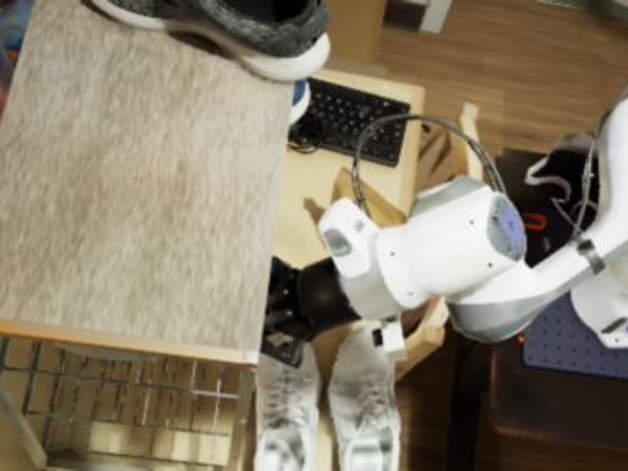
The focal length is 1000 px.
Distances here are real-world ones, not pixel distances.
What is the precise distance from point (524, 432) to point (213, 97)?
870 millimetres

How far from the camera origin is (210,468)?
155.9 cm

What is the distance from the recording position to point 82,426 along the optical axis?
1.56 meters

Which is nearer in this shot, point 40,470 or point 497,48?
point 40,470

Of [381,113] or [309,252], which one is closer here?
[309,252]

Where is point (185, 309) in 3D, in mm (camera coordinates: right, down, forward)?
(-127, 73, 994)

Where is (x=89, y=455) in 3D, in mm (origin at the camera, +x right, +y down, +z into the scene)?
(-344, 337, 1546)

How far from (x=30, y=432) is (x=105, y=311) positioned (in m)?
0.46

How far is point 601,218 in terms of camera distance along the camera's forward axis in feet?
3.56

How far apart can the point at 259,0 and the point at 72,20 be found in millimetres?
207

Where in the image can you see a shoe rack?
[97, 221]

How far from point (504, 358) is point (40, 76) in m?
0.96

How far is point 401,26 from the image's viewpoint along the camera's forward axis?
2877 millimetres

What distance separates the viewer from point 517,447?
240.9 cm

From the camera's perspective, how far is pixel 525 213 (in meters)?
1.80

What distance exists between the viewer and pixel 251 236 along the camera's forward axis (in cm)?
103.6

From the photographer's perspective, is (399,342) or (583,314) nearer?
(399,342)

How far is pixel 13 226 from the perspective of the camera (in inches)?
39.76
